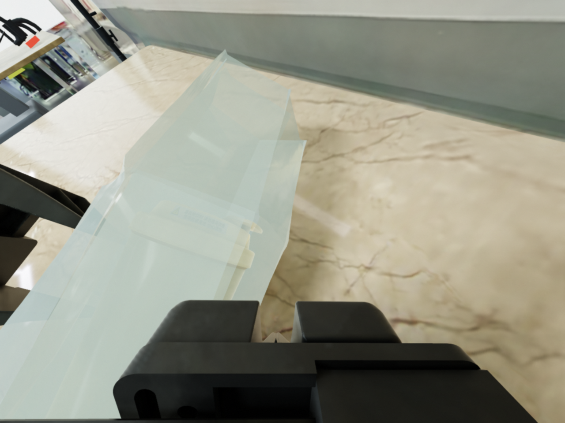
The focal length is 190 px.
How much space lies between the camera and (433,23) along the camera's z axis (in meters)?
0.159

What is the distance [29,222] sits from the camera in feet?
0.544

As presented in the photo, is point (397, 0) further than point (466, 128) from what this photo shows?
No

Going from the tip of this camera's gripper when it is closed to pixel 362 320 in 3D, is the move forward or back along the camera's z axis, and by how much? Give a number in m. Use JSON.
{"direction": "back", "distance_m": 0.097}

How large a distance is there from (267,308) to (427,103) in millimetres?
278

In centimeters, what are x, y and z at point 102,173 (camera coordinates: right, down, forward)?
(-31.2, -6.6, 33.2)

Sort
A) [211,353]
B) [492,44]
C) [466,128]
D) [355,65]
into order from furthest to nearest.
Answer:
[355,65] → [466,128] → [492,44] → [211,353]

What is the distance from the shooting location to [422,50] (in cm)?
18.0

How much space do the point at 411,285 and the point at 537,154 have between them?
0.164m

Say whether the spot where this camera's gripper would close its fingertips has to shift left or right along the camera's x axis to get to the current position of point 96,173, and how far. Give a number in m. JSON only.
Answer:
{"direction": "left", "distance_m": 0.321}

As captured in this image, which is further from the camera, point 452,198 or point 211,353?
point 452,198

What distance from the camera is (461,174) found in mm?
175

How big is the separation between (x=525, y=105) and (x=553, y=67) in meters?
0.035

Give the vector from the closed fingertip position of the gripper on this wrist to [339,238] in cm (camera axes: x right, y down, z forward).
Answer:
(5.7, -6.6, 3.8)

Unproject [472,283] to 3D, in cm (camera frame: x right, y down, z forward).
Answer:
(13.5, 5.2, 13.6)

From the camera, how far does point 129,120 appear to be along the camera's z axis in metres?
0.406

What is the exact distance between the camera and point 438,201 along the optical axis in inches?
6.63

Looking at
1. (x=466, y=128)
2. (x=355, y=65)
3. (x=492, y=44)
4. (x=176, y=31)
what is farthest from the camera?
(x=176, y=31)

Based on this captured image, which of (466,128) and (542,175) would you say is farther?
(466,128)

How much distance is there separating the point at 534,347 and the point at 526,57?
202 mm

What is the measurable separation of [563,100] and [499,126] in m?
0.041

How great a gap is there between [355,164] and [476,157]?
0.345ft

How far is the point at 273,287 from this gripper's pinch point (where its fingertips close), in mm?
39

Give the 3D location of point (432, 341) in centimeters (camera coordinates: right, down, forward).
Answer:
(10.0, 8.6, 12.7)

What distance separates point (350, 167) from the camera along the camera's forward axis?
20.8 centimetres

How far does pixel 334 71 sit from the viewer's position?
26.5 cm

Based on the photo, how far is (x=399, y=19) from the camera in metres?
0.171
